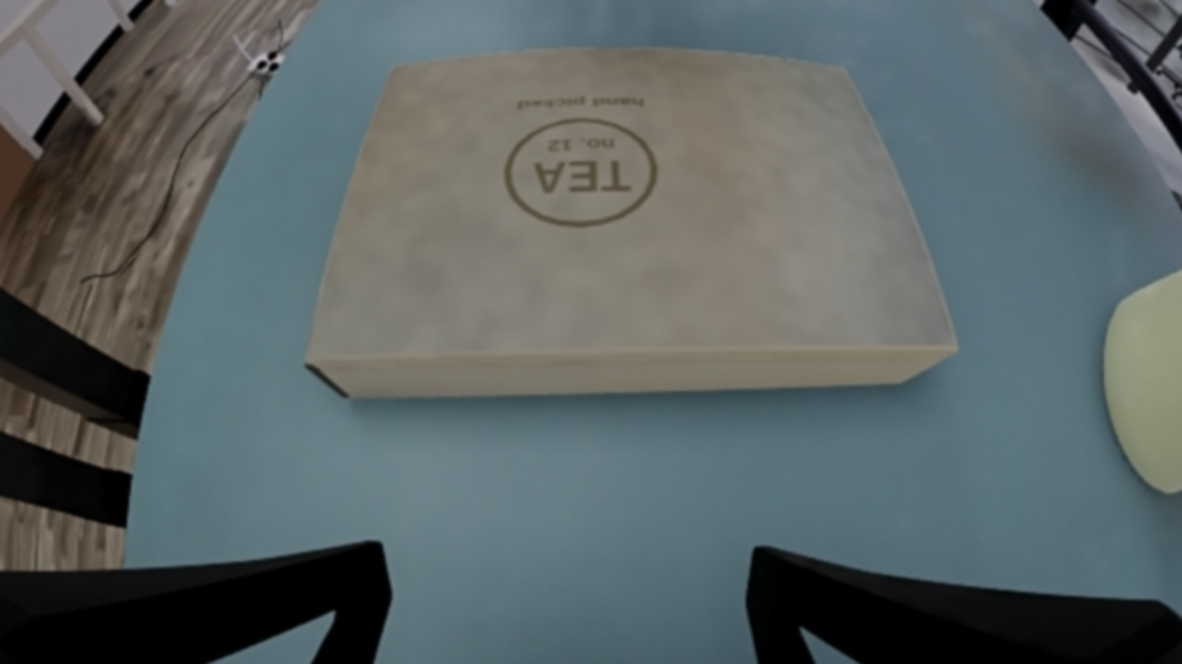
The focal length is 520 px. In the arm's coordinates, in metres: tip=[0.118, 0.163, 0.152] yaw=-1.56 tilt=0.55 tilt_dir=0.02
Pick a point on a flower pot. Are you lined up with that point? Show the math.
Flower pot: pixel (1179, 391)
Spot straight below the gripper: (578, 571)
Offset right in the picture ≈ 0.287 m
Offset up in the picture ≈ 0.045 m
Picture right, in the arm's axes = (cos(yaw), sin(yaw)) = (cos(-1.56), sin(-1.56)) = (0.011, -1.000)
Picture up, in the arm's axes = (-sin(yaw), cos(yaw)) = (1.000, 0.011)
Move = offset right × picture right + offset up × picture up = 0.287 × (0.011, -1.000) + 0.045 × (1.000, 0.011) = (0.048, -0.287) m
New position = tip + move = (0.118, 0.163) + (0.048, -0.287) = (0.166, -0.124) m
Distance to move = √(0.048² + (-0.287)²) = 0.291 m
Lined up (within 0.02 m)? 0.291 ≥ 0.02, so no
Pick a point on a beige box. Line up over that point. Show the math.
Beige box: pixel (587, 203)
Spot straight below the gripper: (578, 571)
Offset right in the picture ≈ 0.002 m
Offset up in the picture ≈ 0.117 m
Picture right, in the arm's axes = (cos(yaw), sin(yaw)) = (cos(-1.56), sin(-1.56)) = (0.011, -1.000)
Picture up, in the arm's axes = (-sin(yaw), cos(yaw)) = (1.000, 0.011)
Move = offset right × picture right + offset up × picture up = 0.002 × (0.011, -1.000) + 0.117 × (1.000, 0.011) = (0.117, -0.001) m
New position = tip + move = (0.118, 0.163) + (0.117, -0.001) = (0.235, 0.162) m
Distance to move = √(0.117² + (-0.001)²) = 0.117 m
Already lined up (within 0.02 m)? 0.117 ≥ 0.02, so no
